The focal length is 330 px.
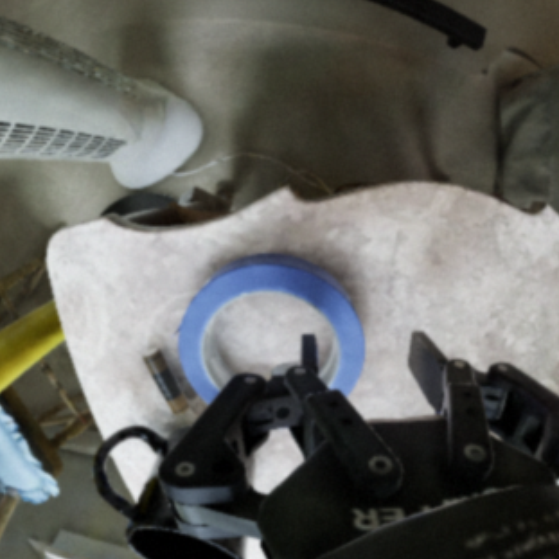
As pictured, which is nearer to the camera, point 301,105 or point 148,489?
point 148,489

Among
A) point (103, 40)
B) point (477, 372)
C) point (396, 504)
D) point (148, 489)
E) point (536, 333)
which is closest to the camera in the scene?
point (396, 504)

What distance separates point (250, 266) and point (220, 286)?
0.065 ft

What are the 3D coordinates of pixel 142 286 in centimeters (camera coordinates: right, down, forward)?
(-8.8, 0.3, 20.1)

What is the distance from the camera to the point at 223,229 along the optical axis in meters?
0.189

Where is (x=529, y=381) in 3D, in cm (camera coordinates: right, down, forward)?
(9.6, 3.7, 9.6)

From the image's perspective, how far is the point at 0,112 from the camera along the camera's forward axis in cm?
21.9

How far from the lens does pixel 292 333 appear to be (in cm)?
20.5

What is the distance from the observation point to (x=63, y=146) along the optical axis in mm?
363

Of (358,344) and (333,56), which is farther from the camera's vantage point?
(333,56)

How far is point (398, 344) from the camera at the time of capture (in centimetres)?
20.4

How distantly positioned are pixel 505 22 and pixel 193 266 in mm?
1000

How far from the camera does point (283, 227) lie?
187 millimetres

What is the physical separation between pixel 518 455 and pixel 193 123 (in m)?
0.745

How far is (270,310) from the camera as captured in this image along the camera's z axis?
20.2 cm

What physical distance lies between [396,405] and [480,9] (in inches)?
37.89

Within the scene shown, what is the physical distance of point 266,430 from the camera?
0.381ft
